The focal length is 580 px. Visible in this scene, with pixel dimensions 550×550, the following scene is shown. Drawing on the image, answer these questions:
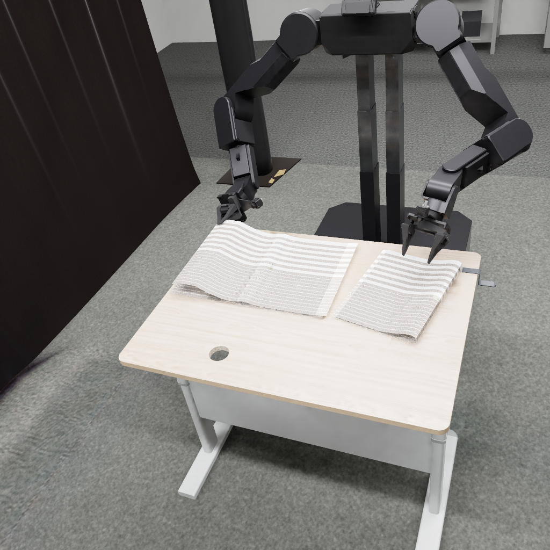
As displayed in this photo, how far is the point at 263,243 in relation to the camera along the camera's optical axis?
1.701 metres

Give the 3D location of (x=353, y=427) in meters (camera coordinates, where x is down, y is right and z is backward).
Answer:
(0.402, 0.208, -1.524)

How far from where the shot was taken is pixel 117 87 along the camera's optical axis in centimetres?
279.2

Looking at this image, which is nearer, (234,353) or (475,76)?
(234,353)

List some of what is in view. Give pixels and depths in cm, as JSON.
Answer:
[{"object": "striped placemat", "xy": [402, 282], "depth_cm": 149.4}]

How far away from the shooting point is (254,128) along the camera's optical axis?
10.439ft

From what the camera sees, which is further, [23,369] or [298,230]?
[298,230]

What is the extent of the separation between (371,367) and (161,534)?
901 mm

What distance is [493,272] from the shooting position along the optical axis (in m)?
2.437

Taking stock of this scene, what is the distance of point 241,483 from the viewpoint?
1.819 metres

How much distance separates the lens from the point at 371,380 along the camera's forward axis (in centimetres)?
126.4

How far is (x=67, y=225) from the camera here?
252.6cm

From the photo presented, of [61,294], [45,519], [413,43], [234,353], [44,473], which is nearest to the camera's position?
[234,353]

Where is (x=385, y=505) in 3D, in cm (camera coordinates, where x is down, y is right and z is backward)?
(67.7, 32.6, -169.7)

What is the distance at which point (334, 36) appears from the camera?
166.6 cm

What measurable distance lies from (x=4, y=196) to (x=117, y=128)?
2.417ft

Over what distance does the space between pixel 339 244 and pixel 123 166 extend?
158.3 centimetres

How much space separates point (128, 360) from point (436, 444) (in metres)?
0.788
